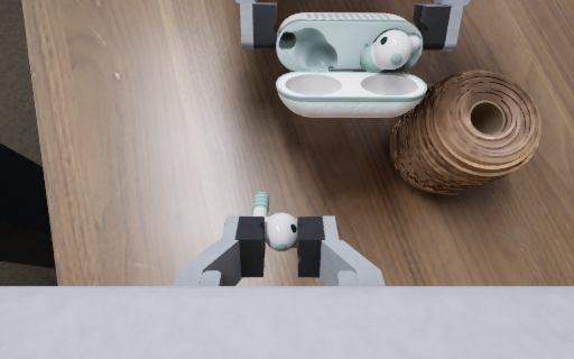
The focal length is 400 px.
Q1. how far do I still have to push forward to be even with the brown thread at (429, 145)
Options: 3.0 inches | 1.7 inches | 9.3 inches | 5.3 inches
A1. 3.0 inches

Q2. Say the move that gets the fingers lined up with the brown thread at (429, 145).
Options: left by 3.3 inches / up by 0.0 inches | right by 3.3 inches / up by 0.0 inches
A2. right by 3.3 inches / up by 0.0 inches

